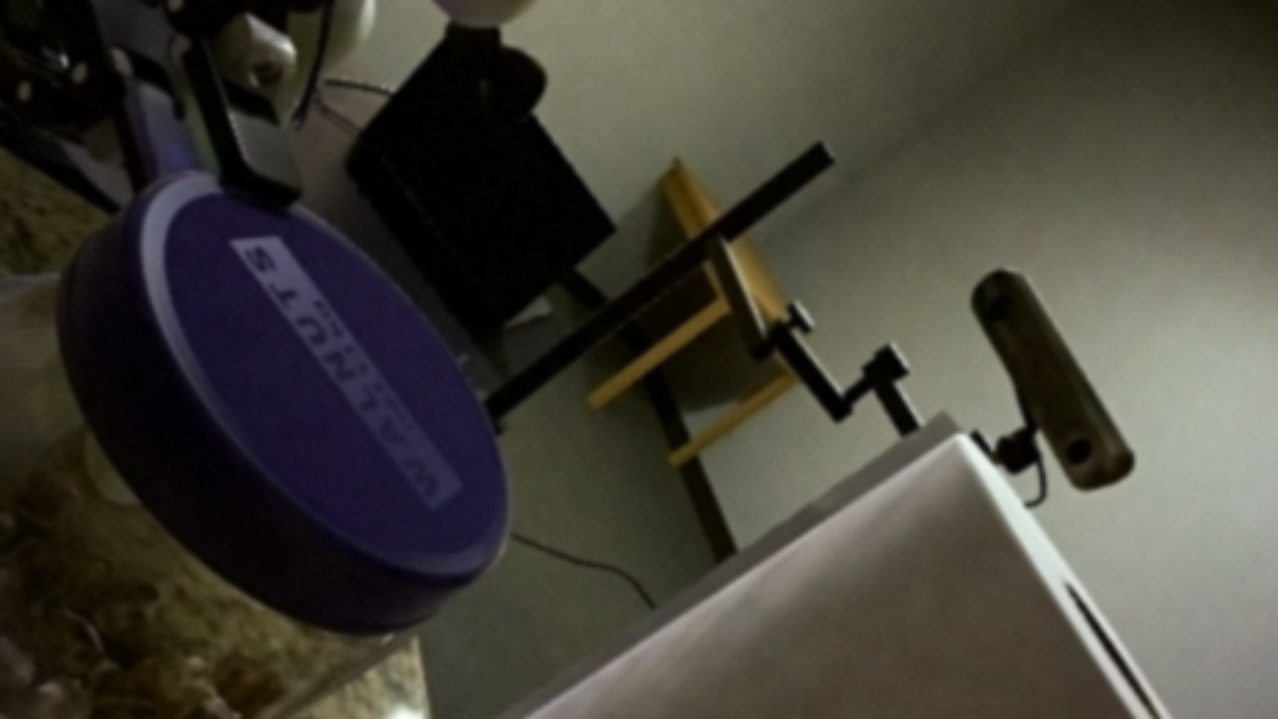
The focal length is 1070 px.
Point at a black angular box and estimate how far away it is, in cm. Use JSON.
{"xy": [479, 183], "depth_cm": 147.9}
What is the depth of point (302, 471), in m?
0.213
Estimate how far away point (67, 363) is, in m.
0.206
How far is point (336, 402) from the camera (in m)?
0.237
